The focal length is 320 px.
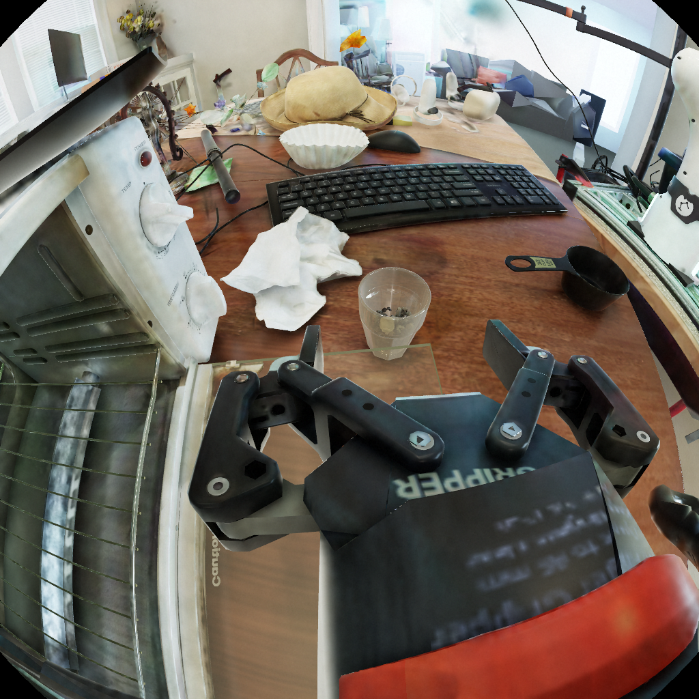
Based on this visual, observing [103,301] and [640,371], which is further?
[640,371]

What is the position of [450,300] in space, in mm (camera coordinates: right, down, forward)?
(98, -48, 296)

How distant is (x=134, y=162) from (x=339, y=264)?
0.209m

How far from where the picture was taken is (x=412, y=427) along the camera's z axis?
0.258 ft

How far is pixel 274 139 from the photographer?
57.6cm

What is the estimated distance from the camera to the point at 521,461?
0.071 metres

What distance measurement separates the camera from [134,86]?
0.080m

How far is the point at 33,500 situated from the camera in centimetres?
15.4

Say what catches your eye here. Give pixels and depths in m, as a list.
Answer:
- white fluted bowl (302, 143): 0.497 m
- artificial flowers (205, 115): 0.593 m
- white crumpled paper towel (282, 298): 0.273 m
- black cup (588, 265): 0.308 m
- black curved tray (94, 105): 0.070 m
- black keyboard (392, 185): 0.390 m

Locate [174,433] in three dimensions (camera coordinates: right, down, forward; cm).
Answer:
(-11.7, 5.6, 18.5)

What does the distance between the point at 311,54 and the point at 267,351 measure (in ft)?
5.373

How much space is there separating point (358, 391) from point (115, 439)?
217 millimetres

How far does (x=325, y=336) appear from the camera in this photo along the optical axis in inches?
10.77

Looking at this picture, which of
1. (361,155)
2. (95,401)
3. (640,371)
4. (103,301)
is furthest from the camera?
(361,155)

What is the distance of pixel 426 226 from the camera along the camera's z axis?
0.365 m

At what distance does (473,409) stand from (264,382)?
0.074m

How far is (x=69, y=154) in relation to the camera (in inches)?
3.41

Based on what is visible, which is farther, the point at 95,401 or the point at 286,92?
the point at 286,92
